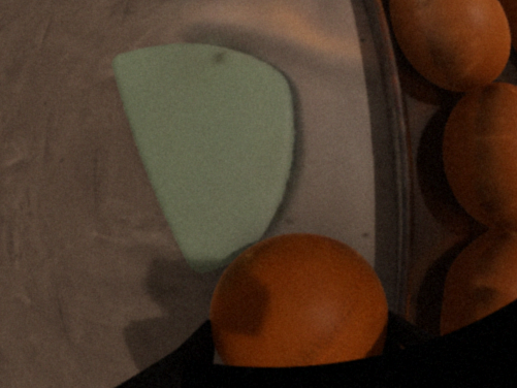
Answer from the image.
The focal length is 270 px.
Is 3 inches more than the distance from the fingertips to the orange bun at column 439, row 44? No.
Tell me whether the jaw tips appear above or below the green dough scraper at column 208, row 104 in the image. Below.
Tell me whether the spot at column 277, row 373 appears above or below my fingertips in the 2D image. Below.
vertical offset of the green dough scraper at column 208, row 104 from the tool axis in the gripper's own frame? 4.2 inches up.
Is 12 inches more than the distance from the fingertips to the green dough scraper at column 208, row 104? Yes.
